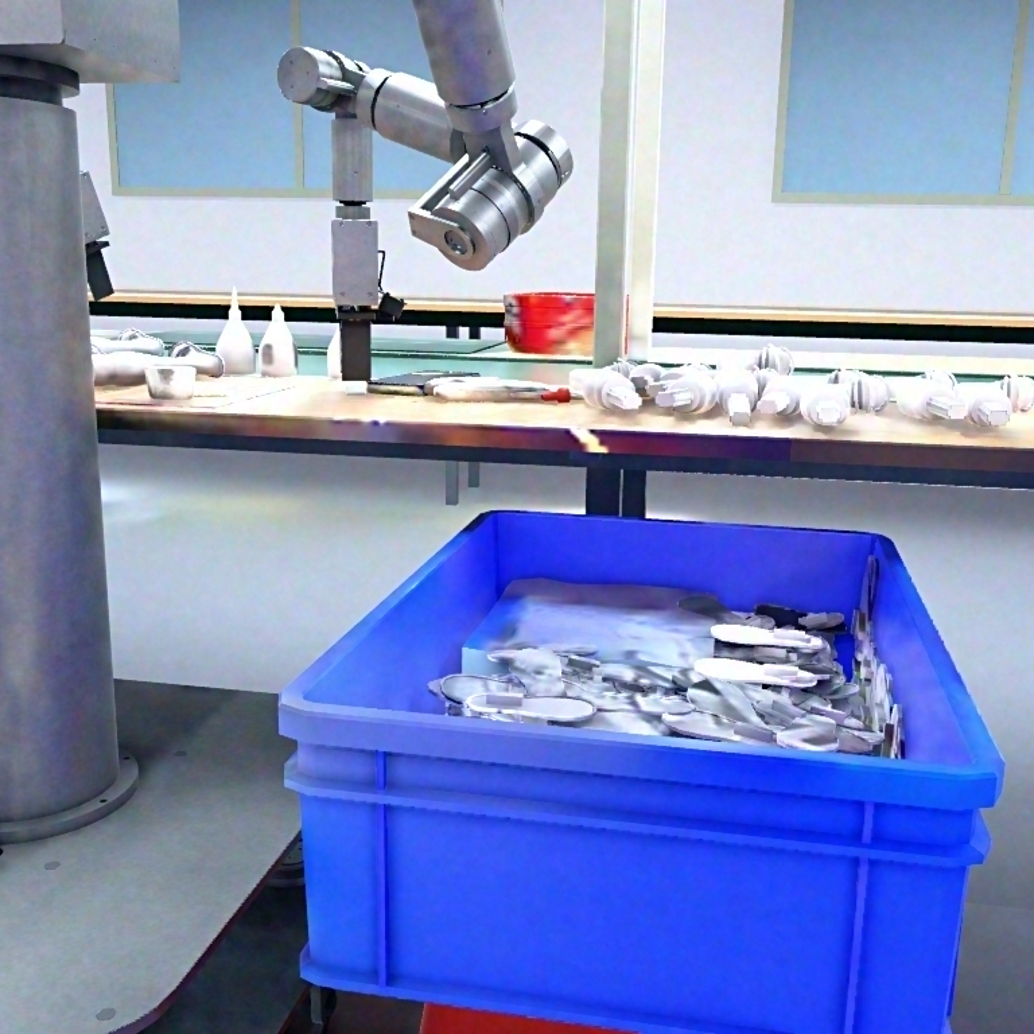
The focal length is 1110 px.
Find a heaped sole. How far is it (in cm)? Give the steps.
Position in the image: (531, 706)
Edges: (466, 702), (596, 710)
Span in pixels = sqrt((596 - 466)**2 + (710 - 702)**2) = 130 px
True span ~ 9.1 cm
Depth = focal length * true span / span in pixels = 1110 * 9.1 / 130 = 77.7 cm
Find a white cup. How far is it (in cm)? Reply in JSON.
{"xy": [166, 389], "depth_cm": 109.1}
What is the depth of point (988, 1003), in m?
1.406
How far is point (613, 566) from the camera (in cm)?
108.5
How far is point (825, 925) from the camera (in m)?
0.586
